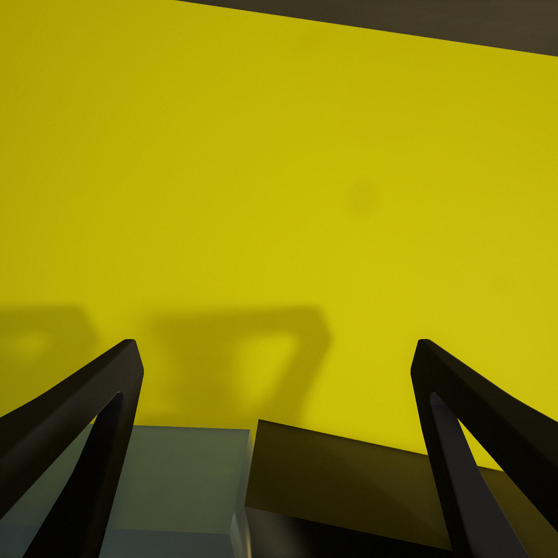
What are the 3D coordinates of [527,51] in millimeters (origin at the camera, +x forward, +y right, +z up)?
(265, 172, 158)

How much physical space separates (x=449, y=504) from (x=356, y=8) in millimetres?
265

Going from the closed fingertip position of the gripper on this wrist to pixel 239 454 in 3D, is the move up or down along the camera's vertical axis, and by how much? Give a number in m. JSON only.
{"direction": "down", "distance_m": 0.037}

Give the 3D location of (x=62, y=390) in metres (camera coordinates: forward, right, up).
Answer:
(0.081, -0.046, -0.024)

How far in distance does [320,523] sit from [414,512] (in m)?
0.032

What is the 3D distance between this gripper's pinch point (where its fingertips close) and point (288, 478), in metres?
0.037

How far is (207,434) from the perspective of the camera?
0.144 metres

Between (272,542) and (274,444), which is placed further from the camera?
(274,444)

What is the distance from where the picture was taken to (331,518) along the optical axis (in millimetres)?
100

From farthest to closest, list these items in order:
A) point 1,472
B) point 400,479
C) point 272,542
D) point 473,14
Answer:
point 473,14 → point 400,479 → point 272,542 → point 1,472

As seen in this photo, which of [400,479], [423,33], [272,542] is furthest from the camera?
[423,33]

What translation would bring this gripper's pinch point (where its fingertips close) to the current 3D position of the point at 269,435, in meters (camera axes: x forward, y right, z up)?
(0.024, -0.003, -0.034)

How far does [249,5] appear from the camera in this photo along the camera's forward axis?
0.243 m

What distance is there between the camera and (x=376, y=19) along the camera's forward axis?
245mm

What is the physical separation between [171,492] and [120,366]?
4.1 centimetres

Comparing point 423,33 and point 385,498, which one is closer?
point 385,498

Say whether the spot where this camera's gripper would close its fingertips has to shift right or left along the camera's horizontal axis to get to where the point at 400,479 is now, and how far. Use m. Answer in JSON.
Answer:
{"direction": "right", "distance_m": 0.041}

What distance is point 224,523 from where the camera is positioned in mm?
97

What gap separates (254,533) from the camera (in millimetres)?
98

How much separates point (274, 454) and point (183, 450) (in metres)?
0.032

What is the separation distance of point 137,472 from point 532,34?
12.84 inches

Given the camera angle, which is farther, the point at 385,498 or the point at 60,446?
the point at 385,498

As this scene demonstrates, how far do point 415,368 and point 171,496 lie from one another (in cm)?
7.8

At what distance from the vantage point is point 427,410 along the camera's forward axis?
0.103 m

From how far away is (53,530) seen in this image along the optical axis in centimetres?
8.6

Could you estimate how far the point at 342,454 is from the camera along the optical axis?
0.135 meters

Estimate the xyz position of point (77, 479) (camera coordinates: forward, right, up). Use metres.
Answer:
(0.092, -0.049, -0.048)
